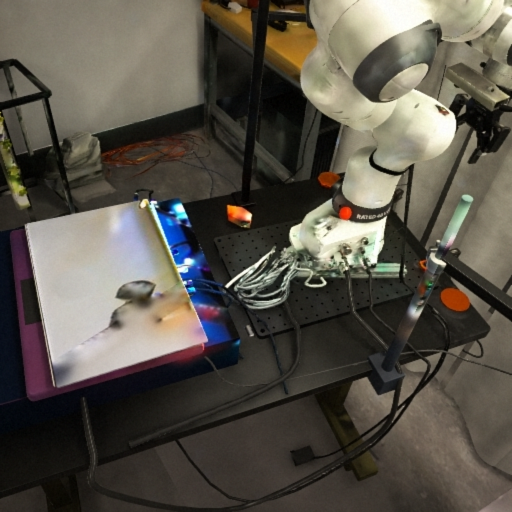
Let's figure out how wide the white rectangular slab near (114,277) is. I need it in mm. 296
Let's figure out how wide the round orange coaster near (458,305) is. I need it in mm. 66
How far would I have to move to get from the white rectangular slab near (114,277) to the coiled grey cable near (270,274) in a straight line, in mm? 341
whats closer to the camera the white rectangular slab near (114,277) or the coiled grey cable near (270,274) white rectangular slab
